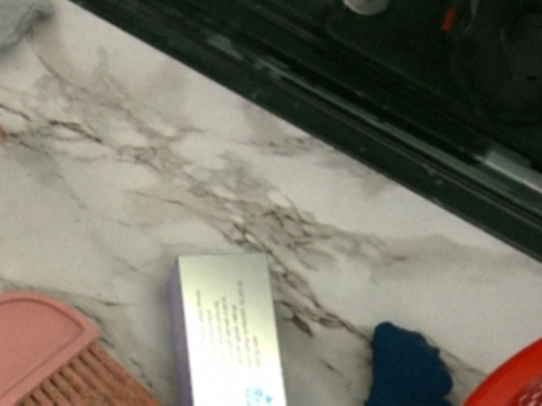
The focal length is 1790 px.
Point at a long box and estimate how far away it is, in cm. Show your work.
Position in the image: (233, 293)
Edge pixels: (171, 336), (276, 325)
Size in the image = sqrt((276 - 171)**2 + (336 - 325)**2) = 106 px
Actual size ~ 5.6 cm
Depth = focal length * actual size / size in the image = 1790 * 5.6 / 106 = 94.6 cm
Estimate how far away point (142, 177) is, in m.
0.961
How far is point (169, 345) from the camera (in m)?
0.919
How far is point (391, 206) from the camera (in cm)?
96.5
